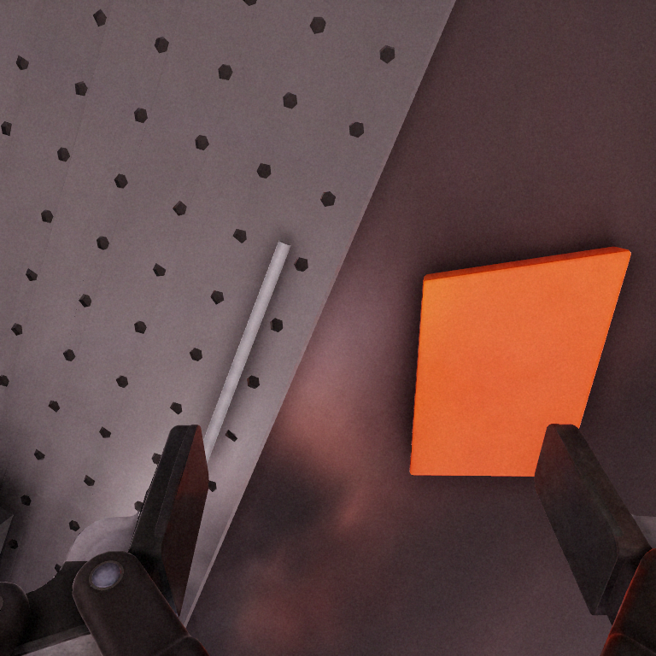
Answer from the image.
distance from fingertips to the surface at (275, 80) (cm)? Number only. 12.0
How should I move — left/right, up/down — so the gripper aims at the surface at (4, 562) (cm)? left: 16.4 / down: 13.0
To grab the orange block at (479, 407), do I steer left or right? right
